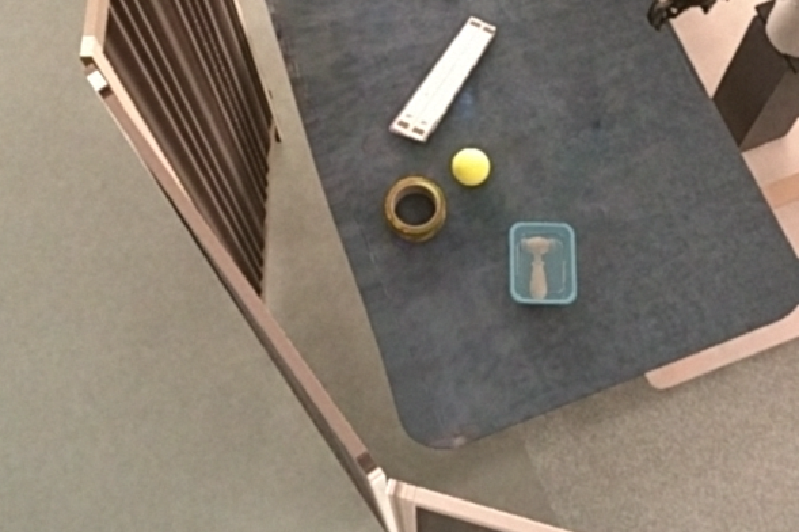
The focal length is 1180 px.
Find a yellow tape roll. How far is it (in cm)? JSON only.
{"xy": [403, 231], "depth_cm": 236.4}
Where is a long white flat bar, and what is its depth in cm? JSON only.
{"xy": [434, 88], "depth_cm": 251.3}
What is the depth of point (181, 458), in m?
3.047
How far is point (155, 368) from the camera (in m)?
3.148
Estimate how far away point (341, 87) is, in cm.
256.6
